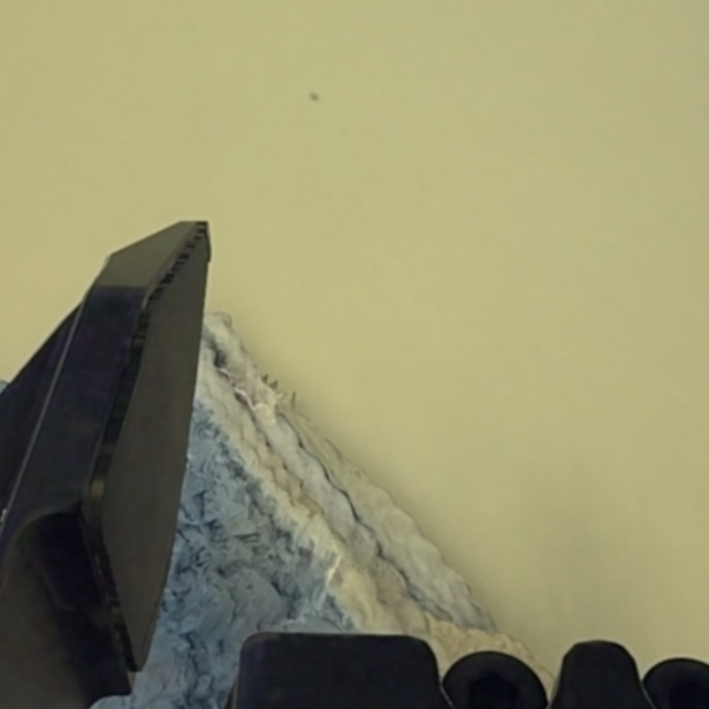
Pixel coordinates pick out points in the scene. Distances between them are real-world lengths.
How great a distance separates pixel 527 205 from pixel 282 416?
11.1 cm

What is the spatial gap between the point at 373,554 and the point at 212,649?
0.119 ft

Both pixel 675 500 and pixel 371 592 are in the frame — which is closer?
pixel 371 592

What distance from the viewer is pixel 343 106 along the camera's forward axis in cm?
26.3

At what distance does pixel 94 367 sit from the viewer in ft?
0.283

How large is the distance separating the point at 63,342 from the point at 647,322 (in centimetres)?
20.2

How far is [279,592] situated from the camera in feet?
0.568

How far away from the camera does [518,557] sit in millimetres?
223

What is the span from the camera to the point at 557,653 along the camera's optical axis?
21.7 centimetres

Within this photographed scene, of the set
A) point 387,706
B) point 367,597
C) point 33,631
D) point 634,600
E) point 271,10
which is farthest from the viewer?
point 271,10

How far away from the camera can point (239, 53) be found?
258 millimetres

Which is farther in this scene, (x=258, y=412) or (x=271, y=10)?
(x=271, y=10)

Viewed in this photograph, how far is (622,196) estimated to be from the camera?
0.286 metres

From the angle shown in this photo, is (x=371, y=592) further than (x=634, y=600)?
No

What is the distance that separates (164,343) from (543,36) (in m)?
0.240

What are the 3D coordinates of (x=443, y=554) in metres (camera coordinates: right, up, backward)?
(0.019, -0.044, -0.217)

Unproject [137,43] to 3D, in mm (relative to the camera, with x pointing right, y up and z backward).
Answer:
(-54, 77, -248)

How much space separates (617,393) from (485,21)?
121mm

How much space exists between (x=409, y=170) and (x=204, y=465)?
118mm

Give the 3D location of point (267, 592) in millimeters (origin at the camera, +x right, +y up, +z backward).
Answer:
(-15, -41, -171)

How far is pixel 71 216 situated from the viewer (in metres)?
0.220

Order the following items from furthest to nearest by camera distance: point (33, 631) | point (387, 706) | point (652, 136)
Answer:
point (652, 136) → point (33, 631) → point (387, 706)

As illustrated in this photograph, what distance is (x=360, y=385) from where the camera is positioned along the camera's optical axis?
8.98 inches
